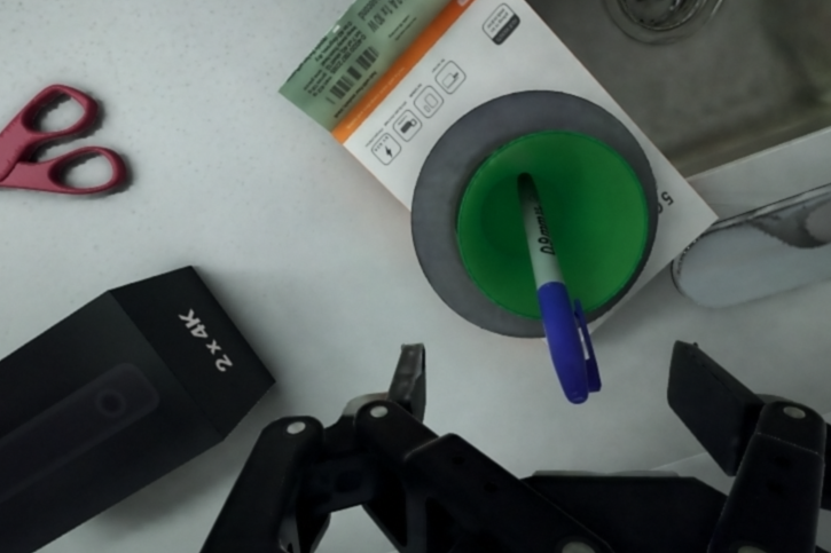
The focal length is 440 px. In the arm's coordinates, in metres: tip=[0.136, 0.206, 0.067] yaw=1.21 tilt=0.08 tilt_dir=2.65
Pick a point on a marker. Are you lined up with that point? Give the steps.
Marker: at (541, 268)
Spot straight below the gripper: (518, 313)
Offset right in the image ≈ 0.006 m
Offset up in the image ≈ 0.026 m
Image right, in the arm's axes = (cos(yaw), sin(yaw)) = (cos(1.21), sin(1.21)) = (0.353, 0.936)
Image up, in the arm's axes = (-sin(yaw), cos(yaw)) = (-0.936, 0.353)
Move = offset right × image right + offset up × image up = 0.006 × (0.353, 0.936) + 0.026 × (-0.936, 0.353) = (-0.022, 0.015) m
Goal = tip + move = (0.136, 0.206) + (-0.022, 0.015) = (0.114, 0.221) m
Distance to move = √((-0.022)² + 0.015²) = 0.027 m
Lined up (within 0.02 m)? 0.027 ≥ 0.02, so no
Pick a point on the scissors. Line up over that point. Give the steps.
Scissors: at (6, 162)
Spot straight below the gripper: (518, 313)
Offset right in the image ≈ -0.321 m
Offset up in the image ≈ 0.080 m
Image right, in the arm's axes = (cos(yaw), sin(yaw)) = (cos(1.21), sin(1.21)) = (0.353, 0.936)
Image up, in the arm's axes = (-sin(yaw), cos(yaw)) = (-0.936, 0.353)
Move = offset right × image right + offset up × image up = -0.321 × (0.353, 0.936) + 0.080 × (-0.936, 0.353) = (-0.188, -0.272) m
Goal = tip + move = (0.136, 0.206) + (-0.188, -0.272) = (-0.052, -0.066) m
Distance to move = √((-0.188)² + (-0.272)²) = 0.331 m
Lined up before moving (within 0.02 m)? 0.331 ≥ 0.02, so no
